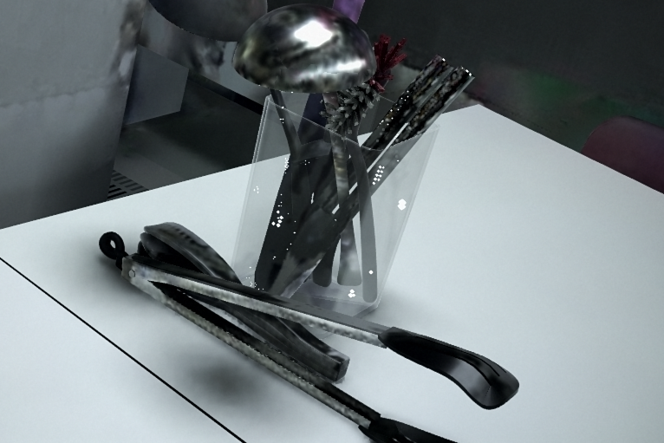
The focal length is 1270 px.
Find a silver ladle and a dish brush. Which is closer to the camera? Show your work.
Silver ladle: at (306, 62), depth ≈ 74.8 cm
Dish brush: at (362, 94), depth ≈ 85.8 cm
Compare the depths: 74.8 < 85.8
Closer to the camera: silver ladle
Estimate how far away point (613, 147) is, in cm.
152.4
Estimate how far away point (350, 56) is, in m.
0.756
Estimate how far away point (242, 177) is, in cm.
118.6
